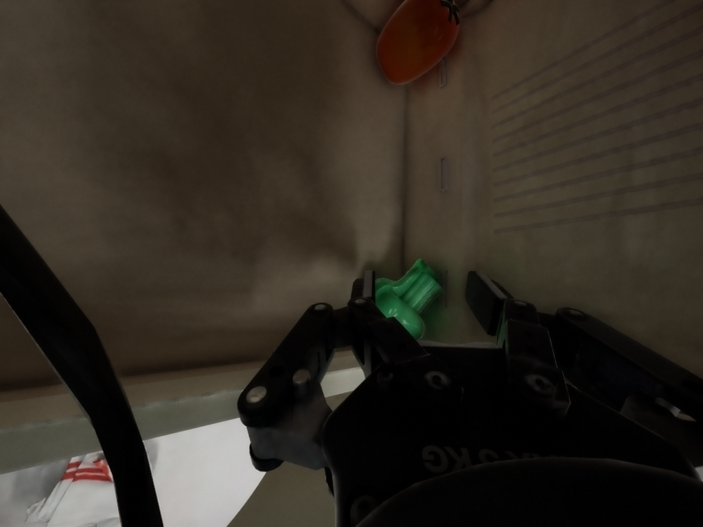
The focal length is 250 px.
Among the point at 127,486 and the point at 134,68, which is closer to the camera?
the point at 127,486

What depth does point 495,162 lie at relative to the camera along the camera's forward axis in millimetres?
174

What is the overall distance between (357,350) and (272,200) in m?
0.103

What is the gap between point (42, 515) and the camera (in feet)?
1.312

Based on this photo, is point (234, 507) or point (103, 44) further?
point (234, 507)

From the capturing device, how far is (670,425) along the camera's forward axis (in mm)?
67

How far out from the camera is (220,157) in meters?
0.138

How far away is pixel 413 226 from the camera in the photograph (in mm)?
218

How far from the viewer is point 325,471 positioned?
6.8cm

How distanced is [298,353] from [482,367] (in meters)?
0.061

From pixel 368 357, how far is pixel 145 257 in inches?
4.38

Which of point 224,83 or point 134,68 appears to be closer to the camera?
point 134,68

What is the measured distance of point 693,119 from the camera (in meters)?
0.109

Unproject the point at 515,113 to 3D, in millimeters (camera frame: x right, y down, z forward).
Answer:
(110, -101, 167)

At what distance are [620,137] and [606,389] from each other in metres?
0.123

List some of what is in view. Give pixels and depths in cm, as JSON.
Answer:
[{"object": "tomato", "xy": [414, 42], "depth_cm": 18.8}]

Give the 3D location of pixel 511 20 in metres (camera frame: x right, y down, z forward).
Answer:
(0.113, -0.171, 0.176)

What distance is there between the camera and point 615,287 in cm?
12.2
